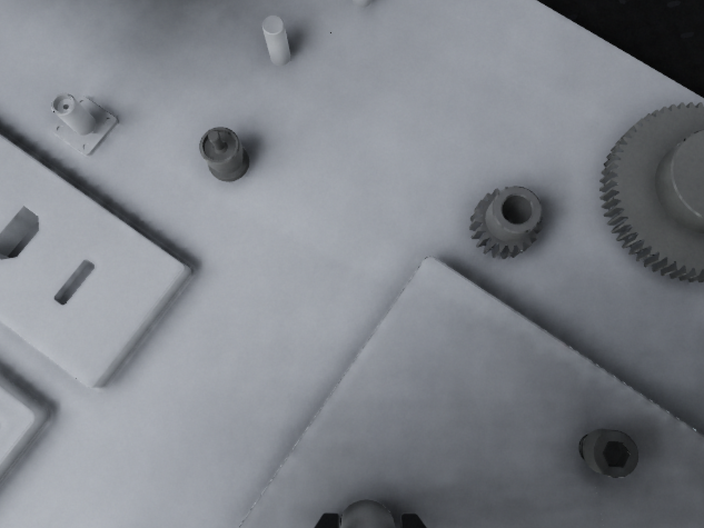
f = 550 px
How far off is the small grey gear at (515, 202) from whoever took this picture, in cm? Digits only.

18.3

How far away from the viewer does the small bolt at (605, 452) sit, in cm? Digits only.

15.5

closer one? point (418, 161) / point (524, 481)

point (524, 481)

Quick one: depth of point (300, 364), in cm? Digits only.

18.6

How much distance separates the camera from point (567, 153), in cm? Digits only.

20.2

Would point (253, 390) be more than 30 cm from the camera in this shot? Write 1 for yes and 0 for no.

0

